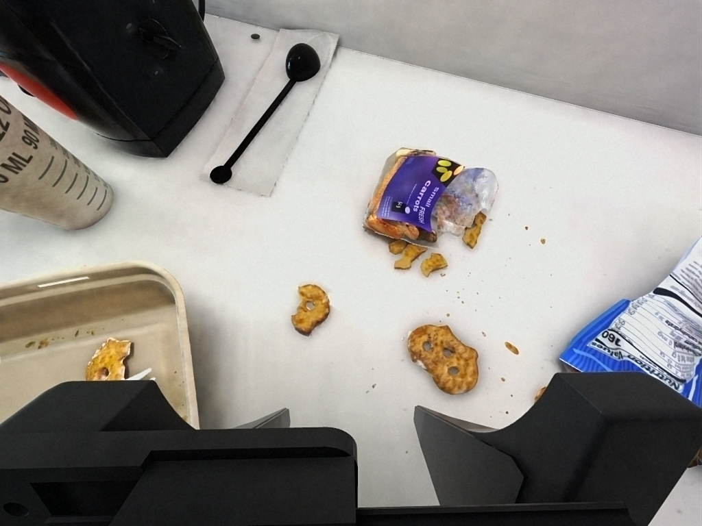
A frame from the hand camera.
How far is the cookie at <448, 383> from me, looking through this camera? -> 199 mm, roughly.
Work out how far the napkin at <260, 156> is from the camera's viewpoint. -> Somewhere near 274 mm.
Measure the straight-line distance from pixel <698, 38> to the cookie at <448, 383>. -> Around 366 mm.
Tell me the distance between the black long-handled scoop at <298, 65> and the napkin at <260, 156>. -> 122 mm or so.
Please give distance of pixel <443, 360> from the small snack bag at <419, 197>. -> I get 134 mm.
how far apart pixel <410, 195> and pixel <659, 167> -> Straight line: 287 mm.
